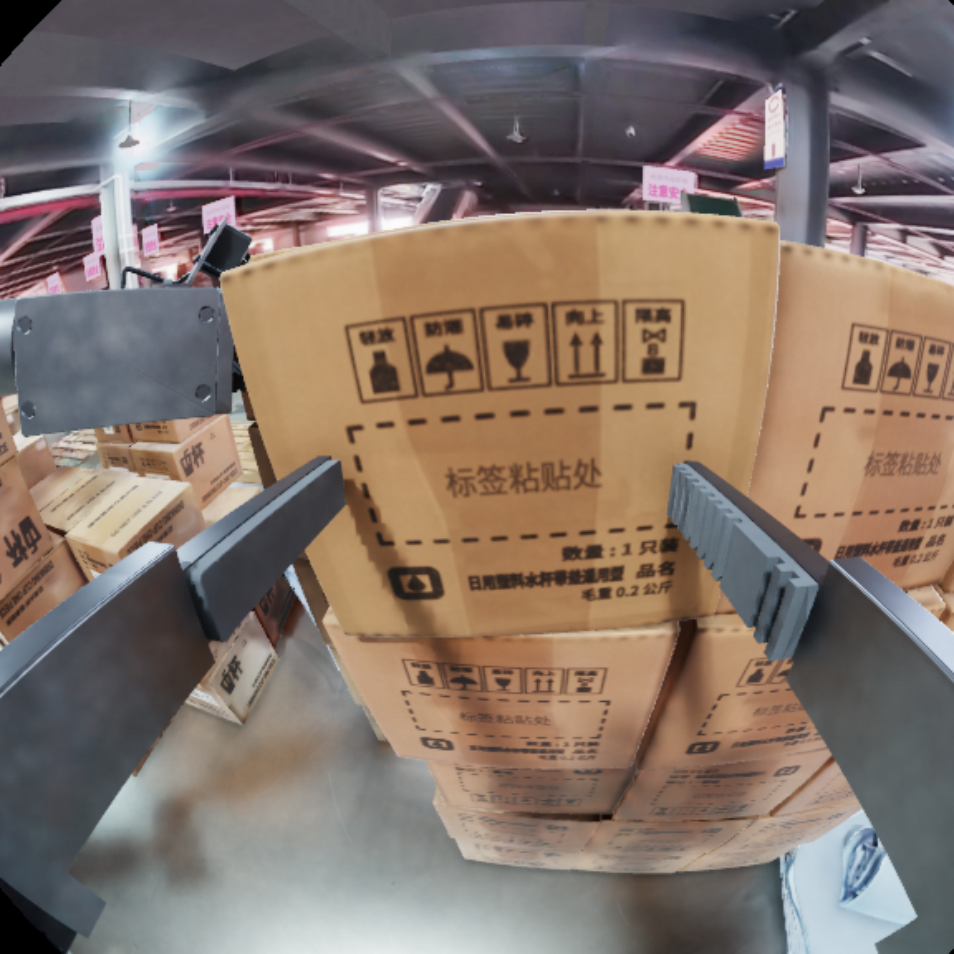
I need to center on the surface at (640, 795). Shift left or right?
Right
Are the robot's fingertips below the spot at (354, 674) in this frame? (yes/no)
No
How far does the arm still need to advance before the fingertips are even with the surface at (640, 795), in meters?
0.065m
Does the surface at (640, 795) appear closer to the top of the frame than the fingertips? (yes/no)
No
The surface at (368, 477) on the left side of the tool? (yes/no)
Yes
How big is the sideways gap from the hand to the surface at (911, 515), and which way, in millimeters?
146mm right
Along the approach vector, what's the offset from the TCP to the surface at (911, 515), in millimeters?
14mm
